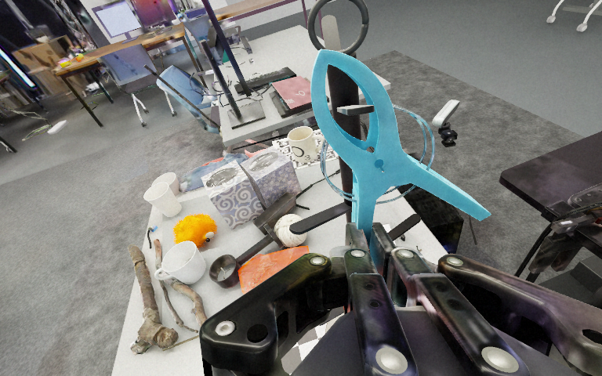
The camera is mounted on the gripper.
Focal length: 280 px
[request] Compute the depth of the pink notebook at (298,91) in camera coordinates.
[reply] 129 cm.
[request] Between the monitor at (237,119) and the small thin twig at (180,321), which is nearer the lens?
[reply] The small thin twig.
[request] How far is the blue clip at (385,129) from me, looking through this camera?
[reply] 13 cm.
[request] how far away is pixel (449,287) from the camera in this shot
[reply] 9 cm.
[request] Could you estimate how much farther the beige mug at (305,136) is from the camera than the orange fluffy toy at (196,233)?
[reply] 25 cm.
